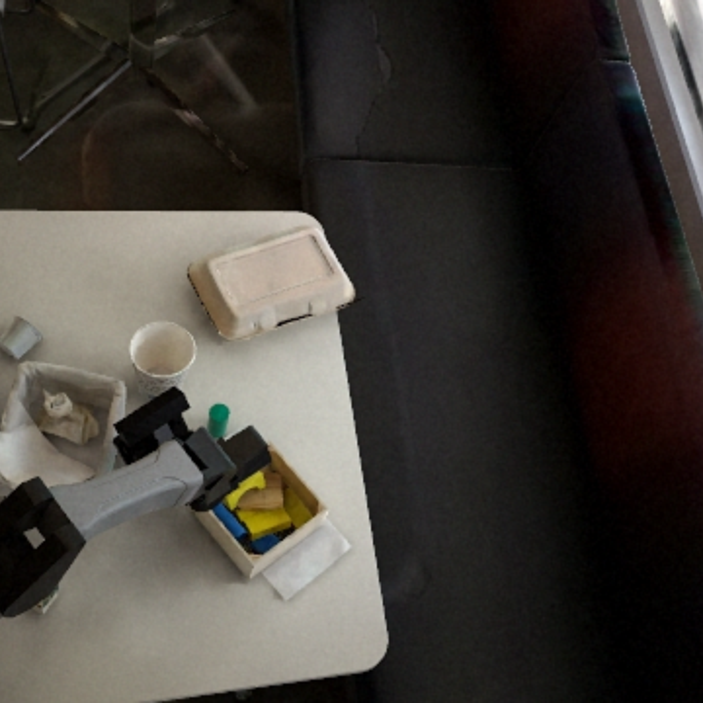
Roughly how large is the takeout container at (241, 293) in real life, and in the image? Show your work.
Real size ≈ 21.9 cm
Edge pixels: (201, 305), (337, 260)
Apparent size = √((337 - 201)² + (305 - 260)²) = 143 px
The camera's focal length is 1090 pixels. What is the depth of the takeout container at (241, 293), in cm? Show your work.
Distance from the camera = focal length × real size / apparent size = 1090 × 21.9 / 143 = 166.9 cm
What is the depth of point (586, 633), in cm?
188.0
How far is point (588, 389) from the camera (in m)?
2.04
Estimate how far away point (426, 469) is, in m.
1.95
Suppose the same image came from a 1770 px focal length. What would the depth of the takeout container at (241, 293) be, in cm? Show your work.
Distance from the camera = focal length × real size / apparent size = 1770 × 21.9 / 143 = 271.1 cm
